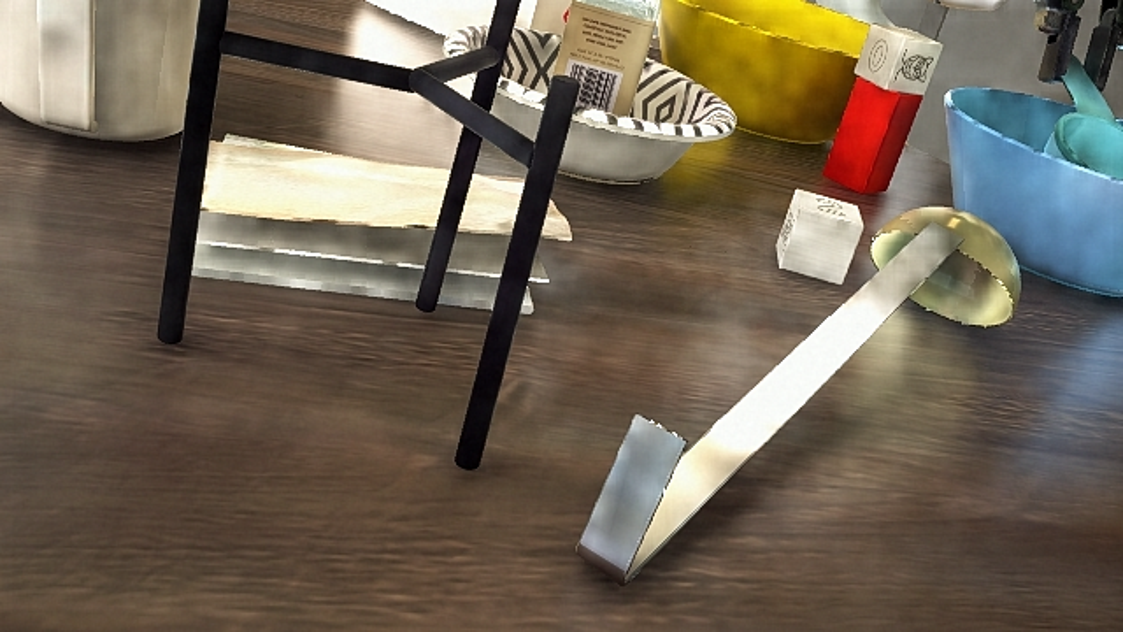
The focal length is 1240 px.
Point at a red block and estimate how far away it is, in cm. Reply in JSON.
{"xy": [879, 129], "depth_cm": 69.1}
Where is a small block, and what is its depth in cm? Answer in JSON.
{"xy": [881, 57], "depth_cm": 68.4}
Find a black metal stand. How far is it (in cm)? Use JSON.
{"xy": [543, 181], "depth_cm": 30.4}
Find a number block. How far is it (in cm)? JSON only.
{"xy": [809, 251], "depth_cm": 55.2}
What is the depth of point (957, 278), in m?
0.552
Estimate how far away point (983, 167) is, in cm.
63.9
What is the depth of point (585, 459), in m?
0.364
